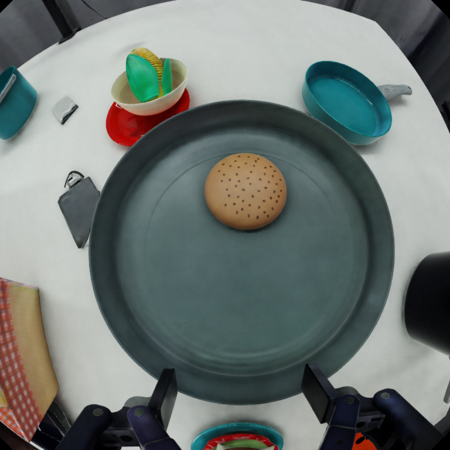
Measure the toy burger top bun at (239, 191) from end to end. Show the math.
Physical size ≈ 6.5 cm
Edges: (204, 191), (286, 191)
Apparent size = 286 − 204 = 82 px
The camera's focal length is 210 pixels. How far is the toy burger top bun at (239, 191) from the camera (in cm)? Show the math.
Distance from the camera = focal length × physical size / apparent size = 210 × 6.5 / 82 = 16.6 cm
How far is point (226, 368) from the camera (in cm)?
15.3
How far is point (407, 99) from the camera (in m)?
0.201
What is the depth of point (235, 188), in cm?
15.4
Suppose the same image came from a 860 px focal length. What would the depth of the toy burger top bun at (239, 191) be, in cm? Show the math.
Distance from the camera = focal length × physical size / apparent size = 860 × 6.5 / 82 = 68.2 cm
